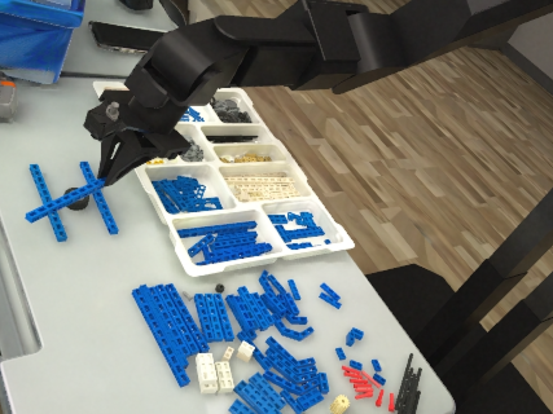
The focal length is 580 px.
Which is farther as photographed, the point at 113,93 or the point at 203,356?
the point at 113,93

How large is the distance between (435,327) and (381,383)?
48.2 centimetres

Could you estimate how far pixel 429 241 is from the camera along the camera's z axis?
2097mm

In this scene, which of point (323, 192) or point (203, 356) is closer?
point (203, 356)

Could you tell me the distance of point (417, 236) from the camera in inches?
82.37

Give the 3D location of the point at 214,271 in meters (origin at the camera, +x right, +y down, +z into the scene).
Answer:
(-0.075, 0.078, 0.702)

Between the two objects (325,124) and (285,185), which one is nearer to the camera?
(285,185)

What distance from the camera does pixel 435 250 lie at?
6.794ft

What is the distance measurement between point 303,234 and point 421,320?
2.169 ft

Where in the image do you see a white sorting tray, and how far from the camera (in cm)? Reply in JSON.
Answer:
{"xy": [219, 188], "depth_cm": 83.6}

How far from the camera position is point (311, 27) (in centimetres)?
75.3

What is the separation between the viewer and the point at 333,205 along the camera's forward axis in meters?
2.033

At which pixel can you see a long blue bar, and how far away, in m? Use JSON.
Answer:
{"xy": [52, 207], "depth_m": 0.642}

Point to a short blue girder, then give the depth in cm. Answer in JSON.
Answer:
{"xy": [253, 335], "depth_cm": 68.3}

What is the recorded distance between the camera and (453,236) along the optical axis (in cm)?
218.4

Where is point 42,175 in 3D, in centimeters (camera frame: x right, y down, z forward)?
(-29.5, -4.0, 73.7)

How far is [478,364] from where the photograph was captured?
1.073m

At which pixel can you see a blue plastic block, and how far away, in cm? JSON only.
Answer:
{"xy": [254, 400], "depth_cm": 61.5}

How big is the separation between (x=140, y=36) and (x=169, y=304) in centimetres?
59.7

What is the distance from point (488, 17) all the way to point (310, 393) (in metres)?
0.544

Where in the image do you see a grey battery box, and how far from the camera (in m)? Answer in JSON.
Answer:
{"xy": [3, 102], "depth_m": 0.773}

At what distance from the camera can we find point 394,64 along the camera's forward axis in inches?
32.88
